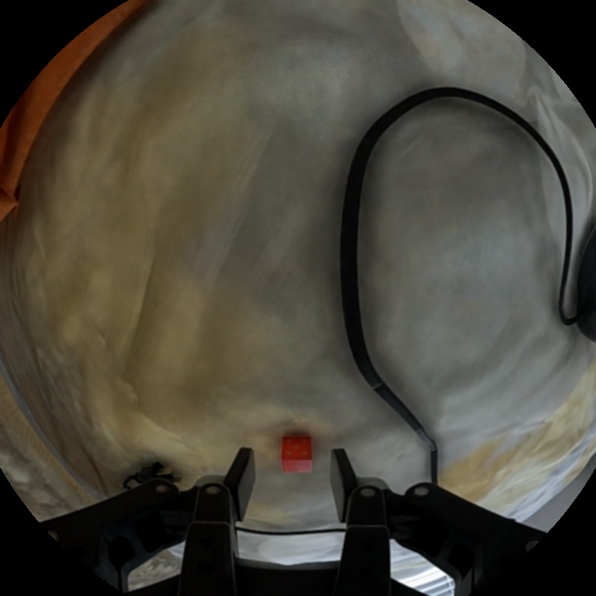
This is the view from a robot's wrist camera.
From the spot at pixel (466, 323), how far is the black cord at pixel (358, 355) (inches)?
As the crow flies, the spot at pixel (466, 323) to the black cord at pixel (358, 355) is 2.3 inches.
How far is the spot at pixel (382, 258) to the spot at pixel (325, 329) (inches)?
distance from the spot at pixel (382, 258) to the spot at pixel (325, 329) is roughly 1.2 inches
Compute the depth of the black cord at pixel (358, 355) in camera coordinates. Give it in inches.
The camera is separated from the black cord at pixel (358, 355) by 2.8 inches.
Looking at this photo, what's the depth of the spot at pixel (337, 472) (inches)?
The depth at the spot at pixel (337, 472) is 3.2 inches.
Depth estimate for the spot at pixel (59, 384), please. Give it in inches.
The spot at pixel (59, 384) is at a depth of 4.1 inches.
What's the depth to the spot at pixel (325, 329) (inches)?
The spot at pixel (325, 329) sits 3.2 inches from the camera.
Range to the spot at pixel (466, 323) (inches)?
From the lens, the spot at pixel (466, 323) is about 3.4 inches away.
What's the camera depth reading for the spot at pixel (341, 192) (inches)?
The spot at pixel (341, 192) is at a depth of 2.8 inches.
